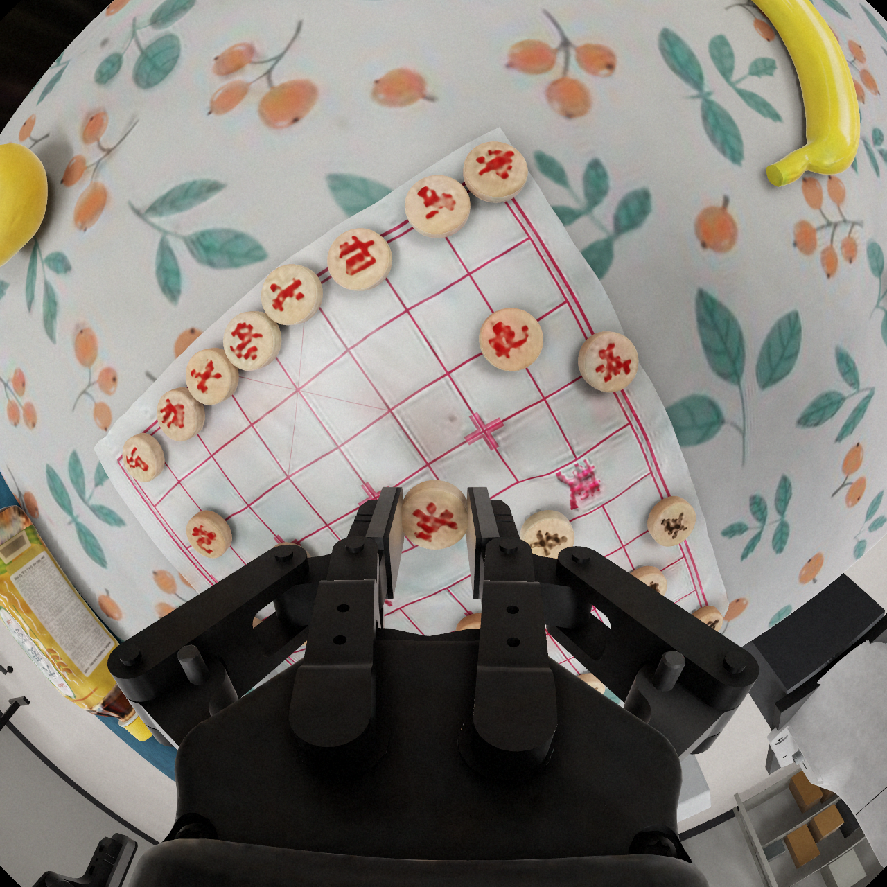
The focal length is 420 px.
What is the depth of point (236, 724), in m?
0.053
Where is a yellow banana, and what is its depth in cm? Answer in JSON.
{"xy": [813, 155], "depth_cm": 11.5}
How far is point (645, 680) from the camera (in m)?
0.069
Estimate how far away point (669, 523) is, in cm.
18.0
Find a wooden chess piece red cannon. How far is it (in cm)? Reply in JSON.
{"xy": [515, 349], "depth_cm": 15.7}
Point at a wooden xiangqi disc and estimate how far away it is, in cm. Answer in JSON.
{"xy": [294, 294], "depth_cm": 15.1}
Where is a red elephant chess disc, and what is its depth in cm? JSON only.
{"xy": [365, 267], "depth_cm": 14.8}
